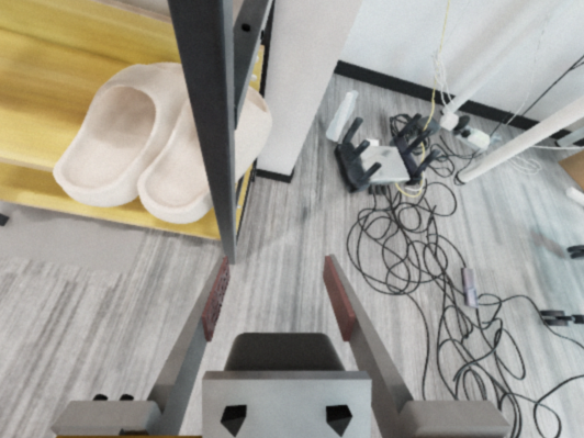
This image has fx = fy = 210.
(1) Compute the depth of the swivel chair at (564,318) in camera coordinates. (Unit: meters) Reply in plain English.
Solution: In this image, the depth of the swivel chair at (564,318) is roughly 0.735 m.
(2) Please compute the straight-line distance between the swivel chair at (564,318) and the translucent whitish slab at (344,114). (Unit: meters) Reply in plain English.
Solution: The distance separating the swivel chair at (564,318) and the translucent whitish slab at (344,114) is roughly 0.965 m.
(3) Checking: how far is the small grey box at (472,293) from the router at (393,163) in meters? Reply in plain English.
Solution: The actual distance between the small grey box at (472,293) and the router at (393,163) is close to 0.509 m.
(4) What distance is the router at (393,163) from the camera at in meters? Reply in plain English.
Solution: The depth at the router at (393,163) is 0.847 m.
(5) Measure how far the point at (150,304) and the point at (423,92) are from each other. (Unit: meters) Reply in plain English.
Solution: Taking depth into account, the point at (150,304) and the point at (423,92) are 1.430 m apart.
